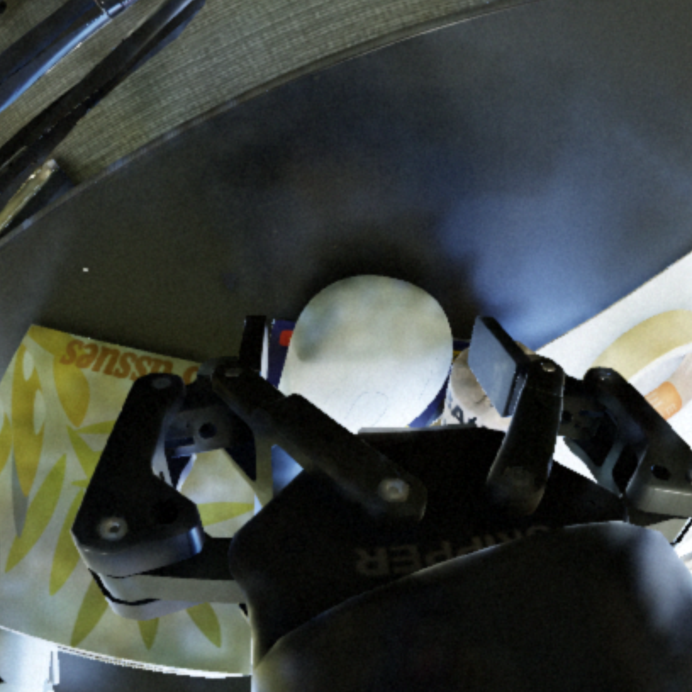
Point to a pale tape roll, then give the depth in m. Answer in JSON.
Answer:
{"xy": [665, 341], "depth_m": 0.186}

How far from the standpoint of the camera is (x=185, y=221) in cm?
14.3

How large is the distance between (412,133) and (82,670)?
766 millimetres

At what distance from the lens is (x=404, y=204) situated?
147 millimetres

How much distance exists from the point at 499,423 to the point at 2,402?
0.646 ft

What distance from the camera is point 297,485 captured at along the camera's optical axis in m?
0.085

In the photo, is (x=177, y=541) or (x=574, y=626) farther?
(x=177, y=541)

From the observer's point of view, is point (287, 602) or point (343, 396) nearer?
point (287, 602)

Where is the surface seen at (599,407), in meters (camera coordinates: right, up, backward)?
(0.078, -0.020, -0.123)

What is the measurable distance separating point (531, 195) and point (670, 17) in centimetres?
8.9

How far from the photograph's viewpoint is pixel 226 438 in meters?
0.118

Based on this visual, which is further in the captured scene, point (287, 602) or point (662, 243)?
point (662, 243)

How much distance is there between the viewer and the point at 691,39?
3.94 inches

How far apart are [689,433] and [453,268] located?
0.331 m

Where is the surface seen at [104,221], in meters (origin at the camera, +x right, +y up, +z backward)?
(-0.086, 0.043, -0.139)

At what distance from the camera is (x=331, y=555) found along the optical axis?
0.071 m

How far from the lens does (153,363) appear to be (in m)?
0.183

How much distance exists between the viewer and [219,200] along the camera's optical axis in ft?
0.457
